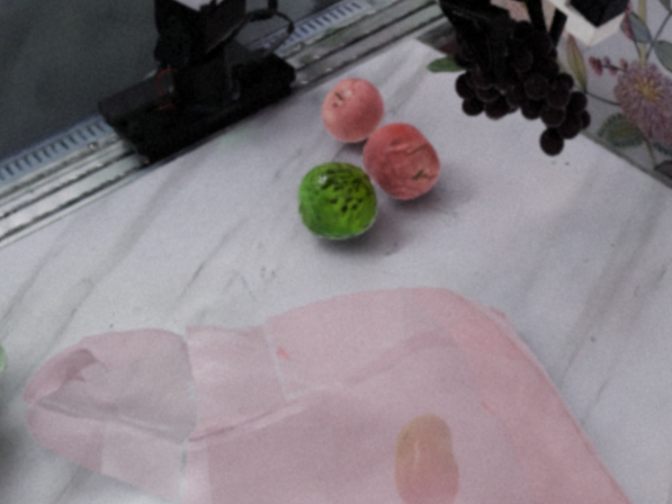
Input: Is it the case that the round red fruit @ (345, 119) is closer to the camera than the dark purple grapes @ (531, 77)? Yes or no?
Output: No
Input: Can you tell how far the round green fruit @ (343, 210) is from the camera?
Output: That's 101.1 cm.
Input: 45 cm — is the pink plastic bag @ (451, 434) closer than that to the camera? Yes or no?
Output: No
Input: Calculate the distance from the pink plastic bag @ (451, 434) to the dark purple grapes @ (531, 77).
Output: Roughly 33.2 cm.
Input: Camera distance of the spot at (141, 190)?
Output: About 113.6 cm from the camera.
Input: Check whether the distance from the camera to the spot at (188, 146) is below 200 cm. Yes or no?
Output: Yes
